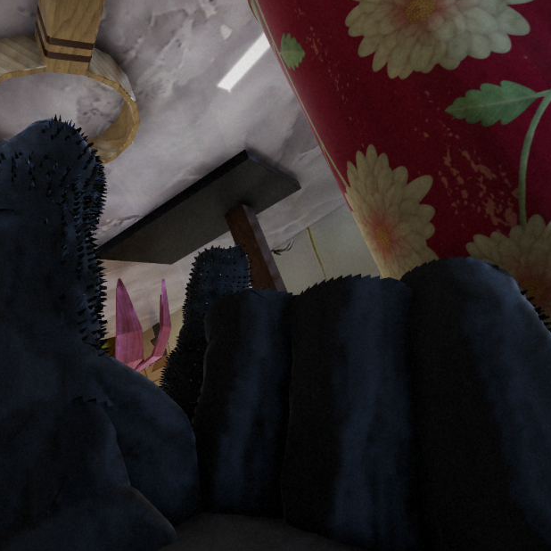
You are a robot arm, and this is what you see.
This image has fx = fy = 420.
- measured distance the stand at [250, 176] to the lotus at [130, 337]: 6.2 inches.
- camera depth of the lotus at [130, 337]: 12.8 inches.
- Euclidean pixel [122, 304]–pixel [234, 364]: 11.2 inches.
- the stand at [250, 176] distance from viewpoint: 12.2 inches.
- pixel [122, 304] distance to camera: 12.7 inches.
